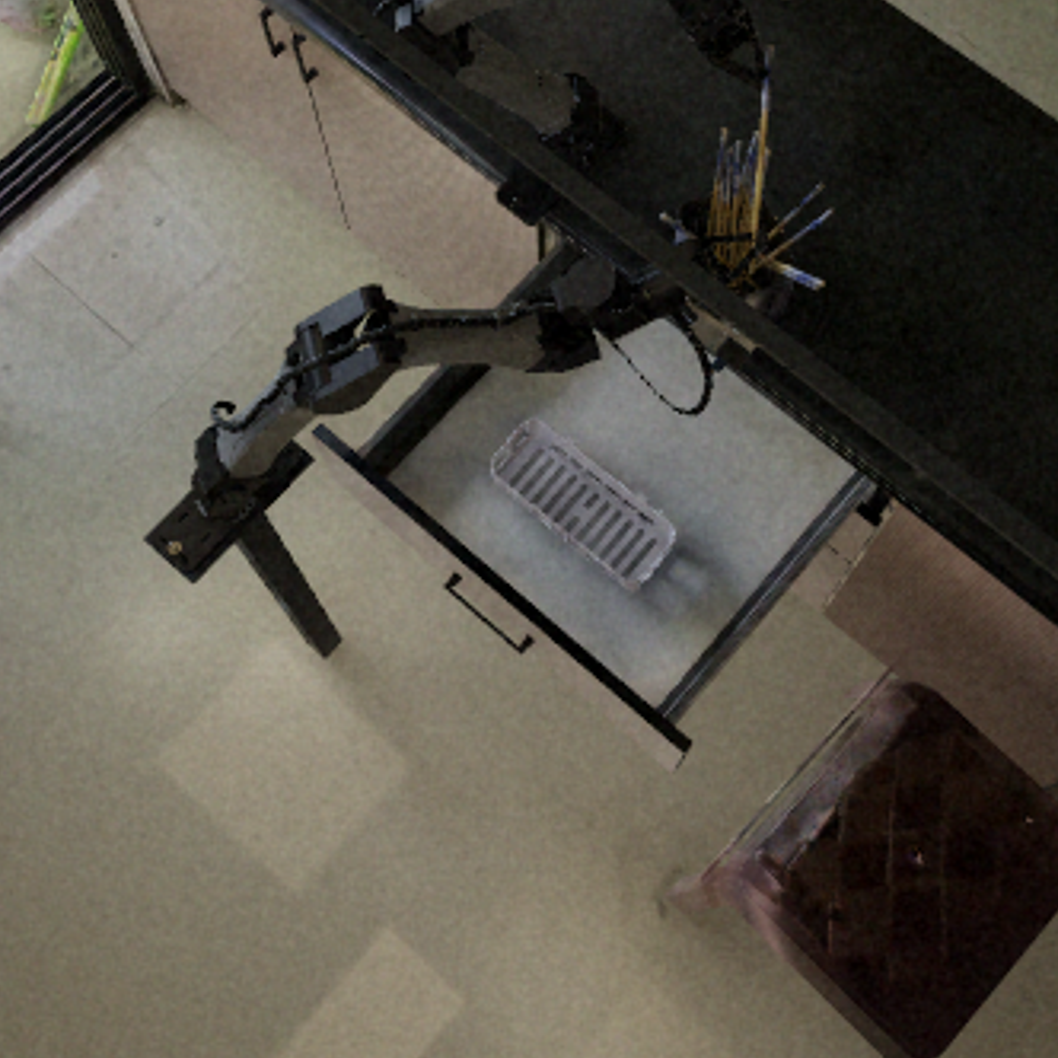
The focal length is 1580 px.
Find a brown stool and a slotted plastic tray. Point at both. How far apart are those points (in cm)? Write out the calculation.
Brown stool: at (868, 919), depth ≈ 216.9 cm
Slotted plastic tray: at (521, 454), depth ≈ 217.4 cm
Gap in the image plane ≈ 79.9 cm
Depth gap = 217.4 - 216.9 = 0.5 cm
Distance = sqrt(gap in the image plane^2 + depth gap^2) = sqrt(79.9^2 + 0.5^2) = 79.9 cm
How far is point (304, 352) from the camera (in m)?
1.634
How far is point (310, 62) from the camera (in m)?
2.380
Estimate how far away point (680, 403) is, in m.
2.210
